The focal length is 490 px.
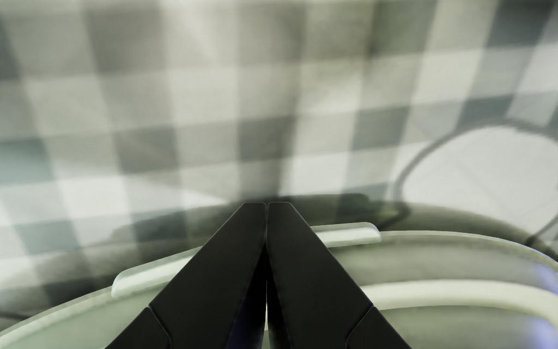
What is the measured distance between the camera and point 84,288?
0.107 metres

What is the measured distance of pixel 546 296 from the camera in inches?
4.65

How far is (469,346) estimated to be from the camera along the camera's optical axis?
0.104m

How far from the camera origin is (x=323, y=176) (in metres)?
0.096

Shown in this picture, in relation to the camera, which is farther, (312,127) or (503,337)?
(503,337)

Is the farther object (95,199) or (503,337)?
(503,337)

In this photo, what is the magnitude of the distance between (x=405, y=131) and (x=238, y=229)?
0.124ft

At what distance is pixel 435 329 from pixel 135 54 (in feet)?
0.260

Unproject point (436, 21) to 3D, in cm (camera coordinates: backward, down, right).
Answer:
(-7.8, -2.4, 2.5)

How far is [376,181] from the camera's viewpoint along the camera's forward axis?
100 mm

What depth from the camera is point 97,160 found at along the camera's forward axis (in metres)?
0.083

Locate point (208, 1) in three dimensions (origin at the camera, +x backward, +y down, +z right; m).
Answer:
(-0.069, -0.024, -0.010)

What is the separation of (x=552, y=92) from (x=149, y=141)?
0.075 metres

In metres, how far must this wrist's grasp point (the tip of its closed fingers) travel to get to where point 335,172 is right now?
0.017

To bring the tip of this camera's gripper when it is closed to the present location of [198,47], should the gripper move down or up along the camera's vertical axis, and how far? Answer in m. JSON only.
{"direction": "up", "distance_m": 0.029}

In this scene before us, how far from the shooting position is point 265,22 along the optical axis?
72 mm

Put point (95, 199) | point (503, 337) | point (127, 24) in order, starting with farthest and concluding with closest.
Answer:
point (503, 337) > point (95, 199) > point (127, 24)

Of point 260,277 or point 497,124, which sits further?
point 497,124

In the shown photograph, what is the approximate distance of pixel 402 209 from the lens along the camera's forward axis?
10.9 centimetres

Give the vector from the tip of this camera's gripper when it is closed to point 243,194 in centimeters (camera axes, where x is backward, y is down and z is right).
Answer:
(-0.3, -0.6, -0.5)

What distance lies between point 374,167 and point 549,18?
39mm

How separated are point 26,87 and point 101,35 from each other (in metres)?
0.014

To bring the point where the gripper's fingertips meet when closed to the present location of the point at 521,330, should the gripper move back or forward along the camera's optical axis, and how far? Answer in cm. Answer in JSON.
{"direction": "forward", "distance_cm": 2.3}

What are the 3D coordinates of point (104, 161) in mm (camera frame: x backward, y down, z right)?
(-83, -2, -29)

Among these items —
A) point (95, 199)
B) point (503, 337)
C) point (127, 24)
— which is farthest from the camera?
point (503, 337)

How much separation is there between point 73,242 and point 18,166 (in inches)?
0.85

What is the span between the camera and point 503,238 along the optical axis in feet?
0.409
